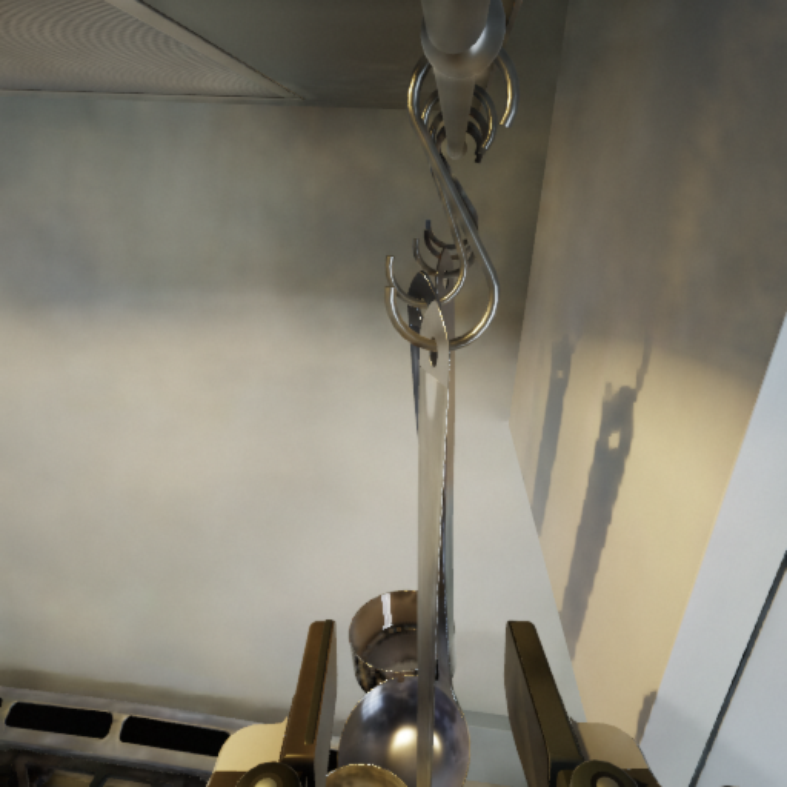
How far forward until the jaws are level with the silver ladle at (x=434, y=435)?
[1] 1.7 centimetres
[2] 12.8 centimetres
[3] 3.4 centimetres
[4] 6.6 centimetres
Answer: [3] 3.4 centimetres
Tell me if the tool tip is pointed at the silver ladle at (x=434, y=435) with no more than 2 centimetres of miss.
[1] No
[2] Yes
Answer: [1] No
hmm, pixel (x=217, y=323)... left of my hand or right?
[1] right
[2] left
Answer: [2] left
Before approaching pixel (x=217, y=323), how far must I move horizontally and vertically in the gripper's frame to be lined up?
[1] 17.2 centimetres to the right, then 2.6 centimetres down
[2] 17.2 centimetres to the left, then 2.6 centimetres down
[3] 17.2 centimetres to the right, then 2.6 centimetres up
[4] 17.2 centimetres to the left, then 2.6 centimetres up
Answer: [4] 17.2 centimetres to the left, then 2.6 centimetres up
